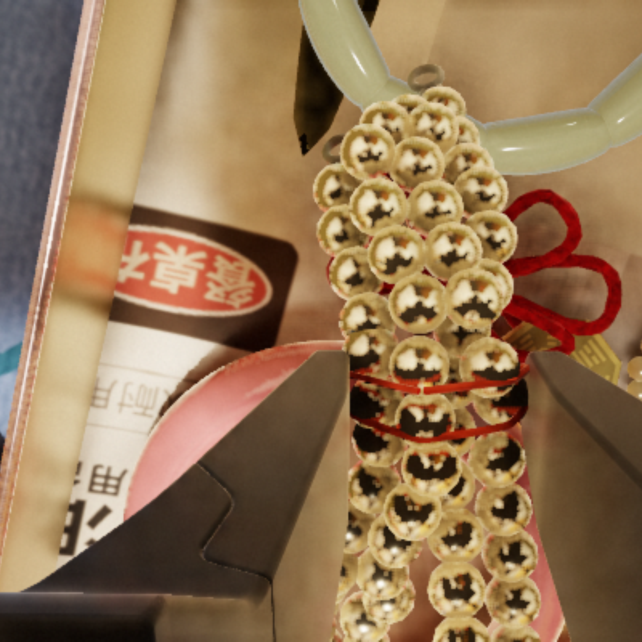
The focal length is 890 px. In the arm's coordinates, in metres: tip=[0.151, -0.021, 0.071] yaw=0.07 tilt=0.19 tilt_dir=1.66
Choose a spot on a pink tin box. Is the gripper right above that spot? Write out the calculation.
Pink tin box: pixel (36, 503)
Where the gripper would land: (403, 301)
Gap right in the picture ~ -0.057 m
Gap up in the picture ~ -0.024 m
Picture right, in the arm's axes = (cos(yaw), sin(yaw)) = (cos(0.07), sin(0.07)) = (0.998, 0.070)
Picture up, in the arm's axes = (-sin(yaw), cos(yaw)) = (-0.070, 0.998)
Move = gap right * picture right + gap up * picture up = -0.057 * (0.998, 0.070) + (-0.024) * (-0.070, 0.998) = (-0.055, -0.028) m
Target = tip + move = (0.151, -0.021) + (-0.055, -0.028) = (0.096, -0.049) m
Distance to move = sqrt((-0.055)**2 + (-0.028)**2) = 0.062 m
Lined up (within 0.02 m)? 0.062 >= 0.02, so no
